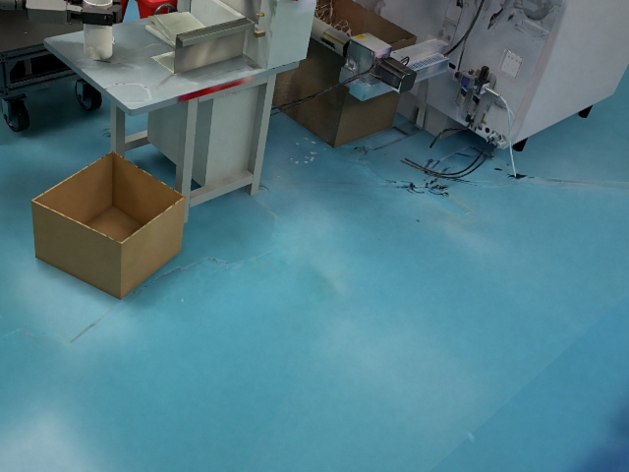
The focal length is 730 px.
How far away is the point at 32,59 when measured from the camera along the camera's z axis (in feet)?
9.632

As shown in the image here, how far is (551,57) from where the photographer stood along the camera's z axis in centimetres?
302.0

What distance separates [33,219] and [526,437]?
5.439 ft

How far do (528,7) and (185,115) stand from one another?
146.0 cm

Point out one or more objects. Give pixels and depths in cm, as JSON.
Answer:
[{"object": "brown cardboard box", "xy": [120, 234], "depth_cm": 256.4}, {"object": "angled metal side guide", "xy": [186, 46], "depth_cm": 232.7}]

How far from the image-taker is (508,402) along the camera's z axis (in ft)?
7.526

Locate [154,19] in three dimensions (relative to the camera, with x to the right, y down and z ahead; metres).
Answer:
(-0.557, -0.756, 2.558)

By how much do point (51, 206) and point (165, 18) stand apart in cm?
77.2

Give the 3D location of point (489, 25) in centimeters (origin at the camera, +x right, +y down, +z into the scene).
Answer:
(72.9, -87.6, 304.7)

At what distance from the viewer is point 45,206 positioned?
2251 millimetres

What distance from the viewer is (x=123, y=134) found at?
2784mm

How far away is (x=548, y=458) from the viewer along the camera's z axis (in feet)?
7.072

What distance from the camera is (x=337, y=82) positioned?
308.5cm

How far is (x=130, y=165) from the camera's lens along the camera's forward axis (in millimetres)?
2505

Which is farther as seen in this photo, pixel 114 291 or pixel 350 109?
pixel 350 109

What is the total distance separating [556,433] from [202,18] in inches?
72.34

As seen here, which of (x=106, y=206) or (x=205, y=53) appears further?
(x=106, y=206)
